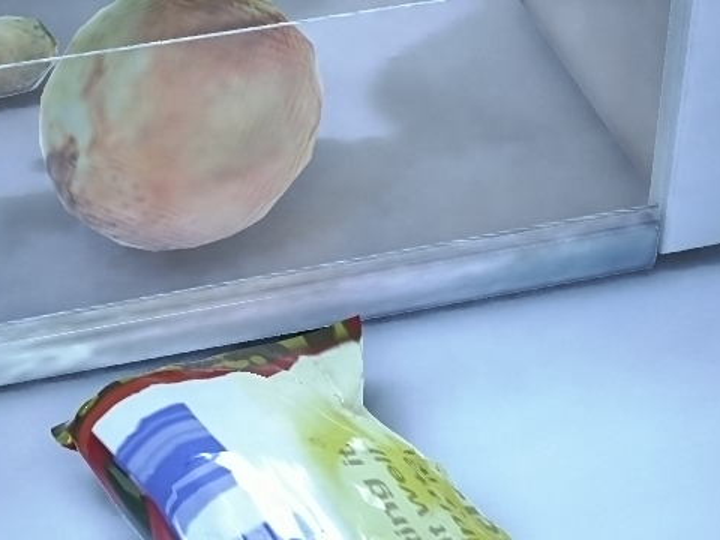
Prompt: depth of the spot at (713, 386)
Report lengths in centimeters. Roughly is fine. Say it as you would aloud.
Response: thirty-one centimetres

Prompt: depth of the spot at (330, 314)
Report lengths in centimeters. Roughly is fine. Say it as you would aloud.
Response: thirty-three centimetres

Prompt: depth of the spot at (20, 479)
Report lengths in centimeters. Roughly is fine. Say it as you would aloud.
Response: thirty centimetres

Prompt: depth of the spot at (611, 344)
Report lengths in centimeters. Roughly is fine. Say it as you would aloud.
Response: thirty-two centimetres

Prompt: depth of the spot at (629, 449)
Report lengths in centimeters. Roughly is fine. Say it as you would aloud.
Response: thirty centimetres

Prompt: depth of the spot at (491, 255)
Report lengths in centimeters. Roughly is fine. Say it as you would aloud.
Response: thirty-three centimetres

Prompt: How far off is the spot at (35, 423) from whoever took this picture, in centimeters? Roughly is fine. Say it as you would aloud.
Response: thirty-one centimetres

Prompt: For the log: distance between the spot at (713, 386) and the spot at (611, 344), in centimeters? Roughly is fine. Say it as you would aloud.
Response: three centimetres

